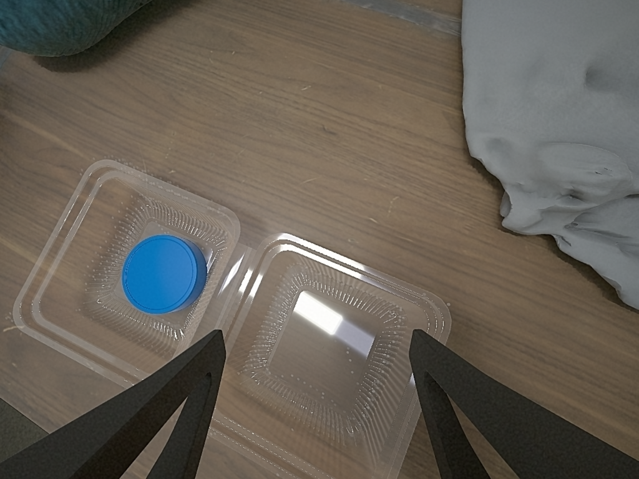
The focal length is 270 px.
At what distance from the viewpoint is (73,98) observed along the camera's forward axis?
0.27 meters

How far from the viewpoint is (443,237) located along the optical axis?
8.51 inches

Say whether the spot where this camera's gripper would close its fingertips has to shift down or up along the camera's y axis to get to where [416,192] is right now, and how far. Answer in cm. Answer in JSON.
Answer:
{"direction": "up", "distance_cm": 7.9}

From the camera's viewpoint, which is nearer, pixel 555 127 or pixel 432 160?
pixel 555 127

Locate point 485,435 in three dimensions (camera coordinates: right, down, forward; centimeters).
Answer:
(3.8, 4.5, 6.3)

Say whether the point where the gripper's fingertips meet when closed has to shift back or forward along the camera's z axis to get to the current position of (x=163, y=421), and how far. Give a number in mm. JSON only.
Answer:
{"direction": "back", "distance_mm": 41}

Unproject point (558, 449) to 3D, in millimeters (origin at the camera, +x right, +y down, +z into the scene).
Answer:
(42, 37, 48)

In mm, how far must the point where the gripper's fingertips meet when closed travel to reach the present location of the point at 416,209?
154

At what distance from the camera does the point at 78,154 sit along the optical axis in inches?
10.30

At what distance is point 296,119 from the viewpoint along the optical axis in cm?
24.5

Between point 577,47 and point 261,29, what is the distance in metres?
0.25

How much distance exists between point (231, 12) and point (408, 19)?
0.17 meters

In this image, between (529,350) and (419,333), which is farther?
(529,350)

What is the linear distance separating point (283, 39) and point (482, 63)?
0.578 ft

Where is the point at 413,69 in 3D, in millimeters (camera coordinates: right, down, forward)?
(83, -151, 241)

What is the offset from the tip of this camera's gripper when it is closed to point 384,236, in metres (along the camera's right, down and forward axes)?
(0.053, -0.043, 0.114)

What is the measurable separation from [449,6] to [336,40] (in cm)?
10.6

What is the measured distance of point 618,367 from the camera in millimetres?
191

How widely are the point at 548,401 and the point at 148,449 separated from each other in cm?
30.2

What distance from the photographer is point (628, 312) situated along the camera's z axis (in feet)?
0.64

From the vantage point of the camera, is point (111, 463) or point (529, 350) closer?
point (111, 463)

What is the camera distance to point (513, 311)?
0.666 feet

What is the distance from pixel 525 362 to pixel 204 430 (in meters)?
0.22

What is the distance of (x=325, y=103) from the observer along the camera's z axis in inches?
9.62

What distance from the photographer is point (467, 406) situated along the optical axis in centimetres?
6.9

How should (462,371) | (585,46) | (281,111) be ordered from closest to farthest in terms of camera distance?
(462,371), (585,46), (281,111)

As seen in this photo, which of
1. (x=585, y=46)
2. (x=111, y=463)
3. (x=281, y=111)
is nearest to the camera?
(x=111, y=463)
